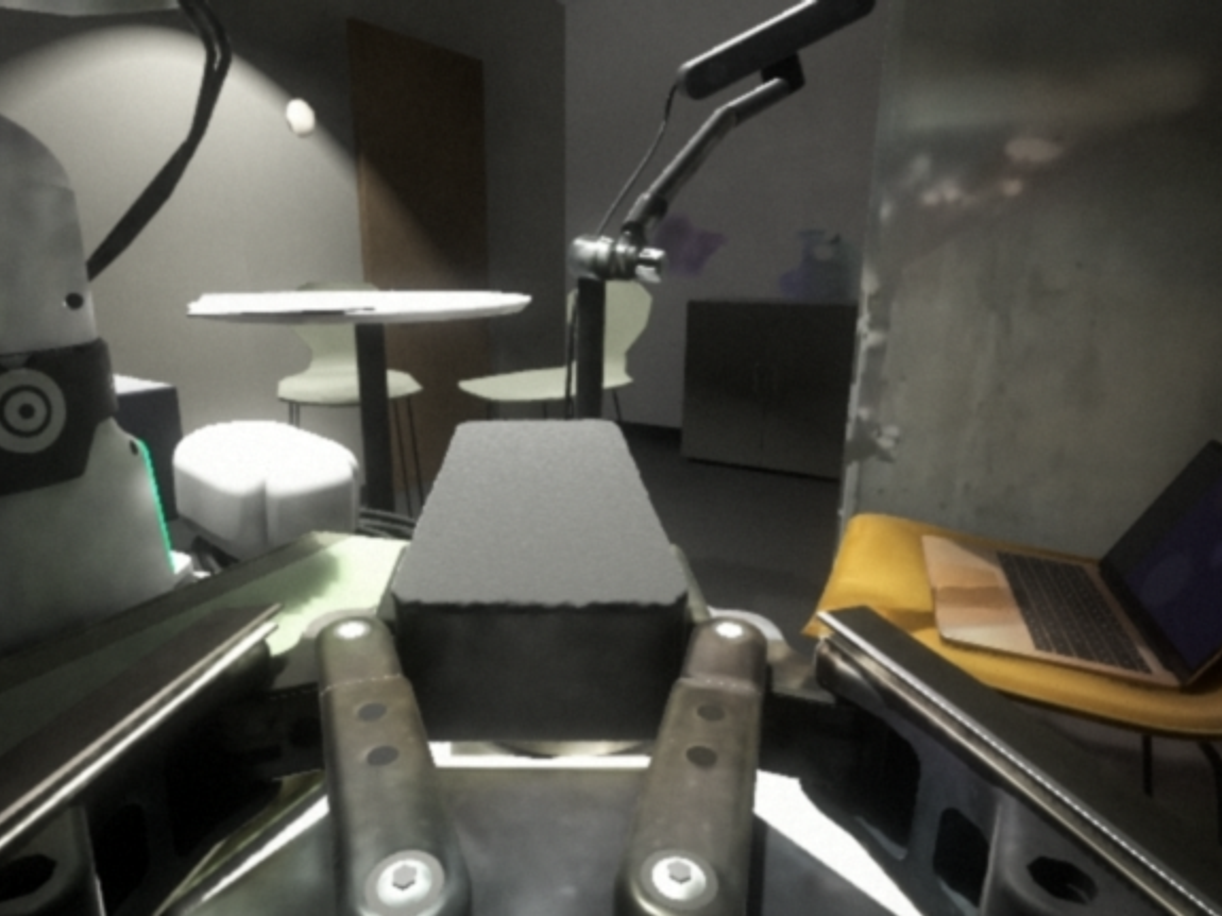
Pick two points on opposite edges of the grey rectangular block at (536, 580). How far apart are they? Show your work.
Physical size ≈ 5.0 cm
Endpoints: (393, 582), (684, 579)
Apparent size = √((684 − 393)² + (582 − 579)²) = 291 px
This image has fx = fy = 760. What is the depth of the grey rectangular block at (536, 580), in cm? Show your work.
Depth = focal length × physical size ÷ apparent size = 760 × 5.0 ÷ 291 = 13.1 cm
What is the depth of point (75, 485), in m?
0.331
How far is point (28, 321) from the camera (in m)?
0.307
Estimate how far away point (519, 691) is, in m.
0.128
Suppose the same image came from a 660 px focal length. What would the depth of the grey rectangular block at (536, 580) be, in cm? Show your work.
Depth = focal length × physical size ÷ apparent size = 660 × 5.0 ÷ 291 = 11.3 cm
